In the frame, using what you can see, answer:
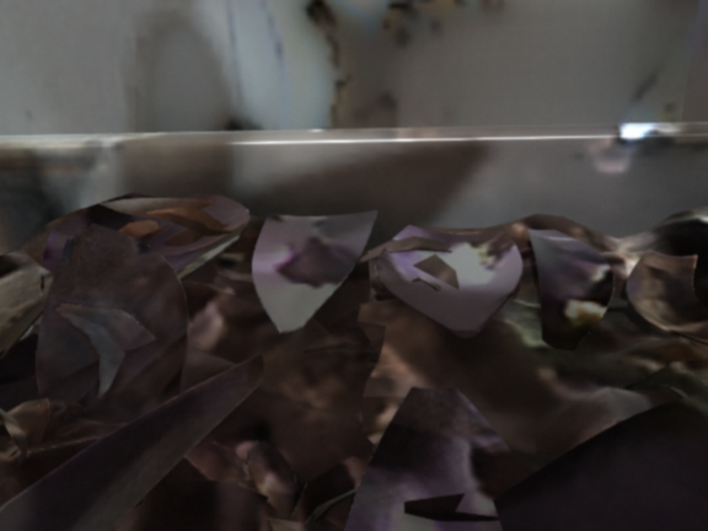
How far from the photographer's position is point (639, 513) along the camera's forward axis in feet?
0.259

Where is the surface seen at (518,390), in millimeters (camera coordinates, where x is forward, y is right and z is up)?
(128, 26, -20)

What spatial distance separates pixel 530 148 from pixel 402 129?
0.031 m

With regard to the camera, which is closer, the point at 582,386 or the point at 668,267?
the point at 582,386

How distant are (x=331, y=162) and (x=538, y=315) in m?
0.071

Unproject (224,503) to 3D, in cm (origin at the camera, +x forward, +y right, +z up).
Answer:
(10.9, -1.8, -3.2)

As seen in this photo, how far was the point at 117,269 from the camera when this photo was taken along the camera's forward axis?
0.474 ft

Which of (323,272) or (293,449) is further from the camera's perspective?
(323,272)

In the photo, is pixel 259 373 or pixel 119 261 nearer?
pixel 259 373

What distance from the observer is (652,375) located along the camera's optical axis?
0.121 meters

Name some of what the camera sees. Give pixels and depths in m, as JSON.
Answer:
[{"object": "leaf", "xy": [298, 274], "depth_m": 0.156}]

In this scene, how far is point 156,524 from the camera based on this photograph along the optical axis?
105mm

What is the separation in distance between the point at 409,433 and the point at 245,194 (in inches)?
4.20

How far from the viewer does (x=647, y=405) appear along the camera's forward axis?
0.114 metres

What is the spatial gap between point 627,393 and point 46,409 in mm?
84

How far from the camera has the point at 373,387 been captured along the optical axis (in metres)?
0.125

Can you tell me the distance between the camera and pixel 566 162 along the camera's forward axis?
0.190 metres

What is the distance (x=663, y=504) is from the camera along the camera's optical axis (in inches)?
3.11
